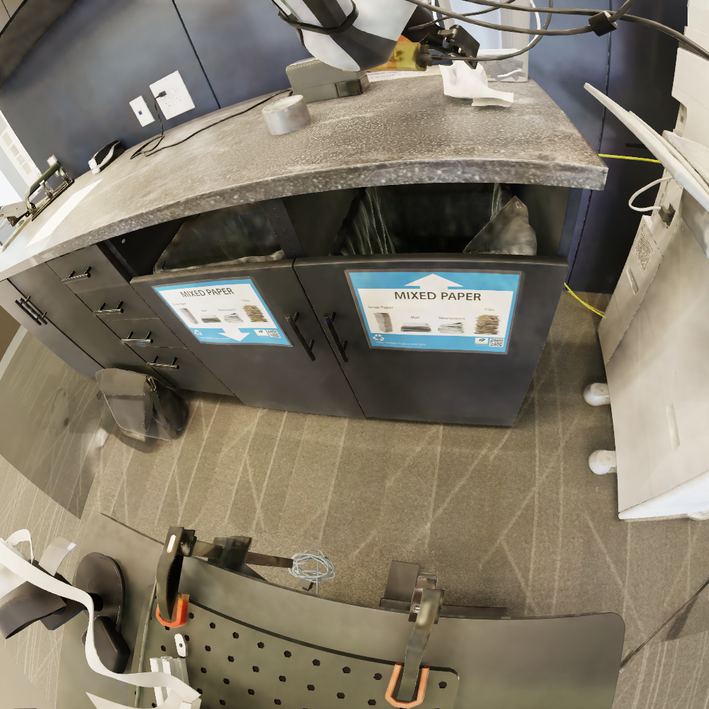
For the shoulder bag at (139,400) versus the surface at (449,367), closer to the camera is the surface at (449,367).
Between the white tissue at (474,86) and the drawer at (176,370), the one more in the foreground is the white tissue.
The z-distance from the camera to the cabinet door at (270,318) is 742 mm.
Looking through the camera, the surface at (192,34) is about 658 mm away.
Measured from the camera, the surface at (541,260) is 478 mm away.
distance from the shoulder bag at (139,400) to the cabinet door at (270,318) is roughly 817 mm
